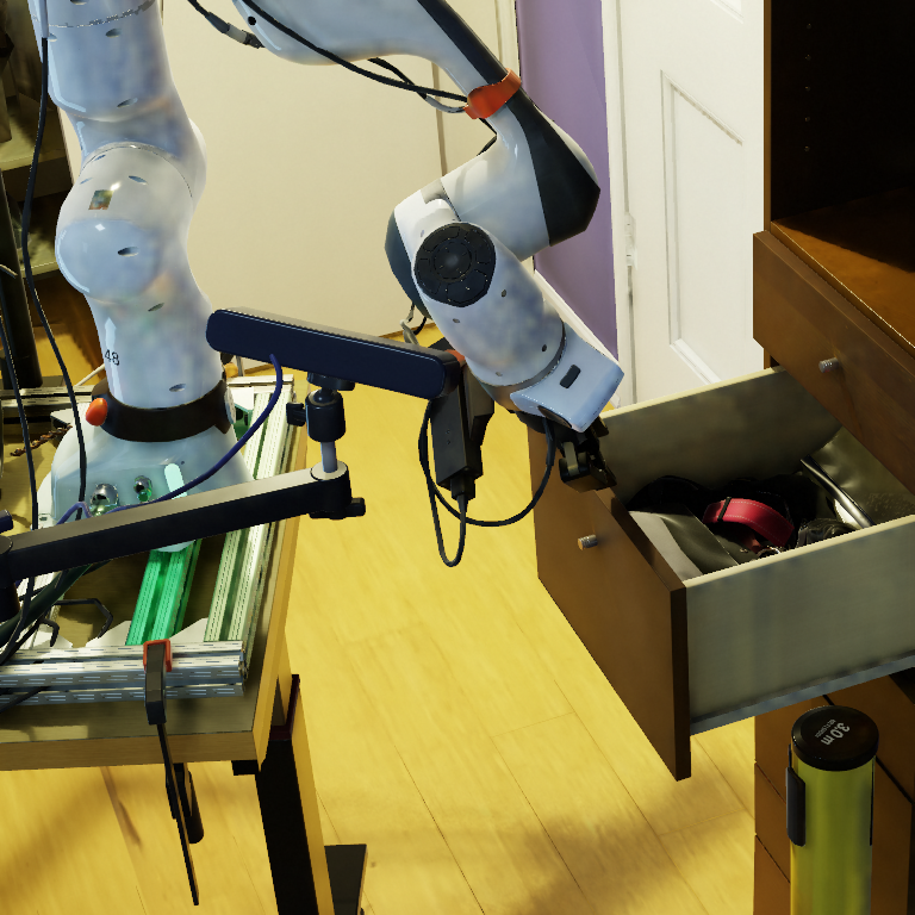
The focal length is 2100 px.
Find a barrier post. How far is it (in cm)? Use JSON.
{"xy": [829, 763], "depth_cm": 155.6}
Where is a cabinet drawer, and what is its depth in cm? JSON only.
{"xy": [881, 371], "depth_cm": 191.8}
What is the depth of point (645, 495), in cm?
216.9
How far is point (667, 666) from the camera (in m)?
1.90
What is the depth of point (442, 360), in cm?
135.6
